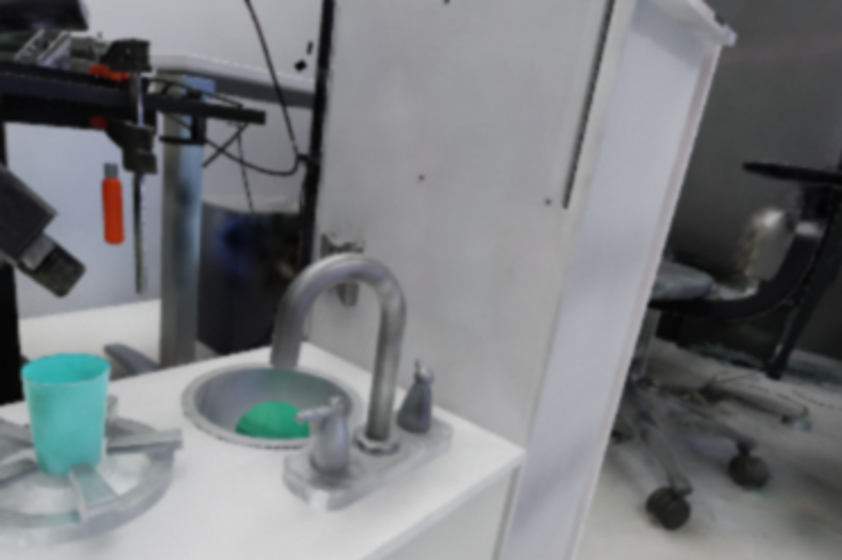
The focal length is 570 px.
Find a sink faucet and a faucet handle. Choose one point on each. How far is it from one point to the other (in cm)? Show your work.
Sink faucet: pixel (302, 302), depth ≈ 36.2 cm
Faucet handle: pixel (416, 420), depth ≈ 46.5 cm
Gap across the image ≈ 12.5 cm
Depth gap = 46.5 - 36.2 = 10.3 cm
Straight-line distance = √(gap across the image² + depth gap²) = √(12.5² + 10.3²) = 16.2 cm
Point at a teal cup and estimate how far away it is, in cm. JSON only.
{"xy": [66, 391], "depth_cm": 33.8}
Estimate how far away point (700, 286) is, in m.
1.205
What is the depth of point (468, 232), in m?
0.504
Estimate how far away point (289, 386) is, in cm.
59.2
